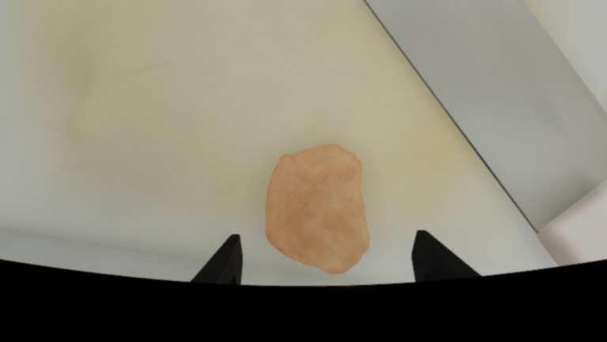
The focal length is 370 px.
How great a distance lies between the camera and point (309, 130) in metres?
0.157

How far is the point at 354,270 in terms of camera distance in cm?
16.2

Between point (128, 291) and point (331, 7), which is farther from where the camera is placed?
point (331, 7)

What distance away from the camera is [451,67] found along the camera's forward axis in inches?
5.89

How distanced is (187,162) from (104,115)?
39mm

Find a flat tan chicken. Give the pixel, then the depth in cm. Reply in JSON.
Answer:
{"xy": [337, 224], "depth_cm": 14.6}

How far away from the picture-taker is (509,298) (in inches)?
0.76

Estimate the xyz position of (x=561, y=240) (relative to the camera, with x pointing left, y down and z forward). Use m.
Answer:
(-0.103, 0.027, 0.148)

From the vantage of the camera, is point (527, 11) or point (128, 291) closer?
point (128, 291)

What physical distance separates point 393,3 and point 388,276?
11.3cm

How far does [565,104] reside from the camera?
15.1 cm

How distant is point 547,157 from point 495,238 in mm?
40

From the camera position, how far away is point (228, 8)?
0.499 ft

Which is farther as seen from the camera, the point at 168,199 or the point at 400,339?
the point at 168,199

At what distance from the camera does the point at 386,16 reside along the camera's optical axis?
0.486 ft

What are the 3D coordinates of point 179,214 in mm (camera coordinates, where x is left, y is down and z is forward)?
(53, 18, 160)

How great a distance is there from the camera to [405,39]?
14.9cm

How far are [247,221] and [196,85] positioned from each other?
0.061 metres
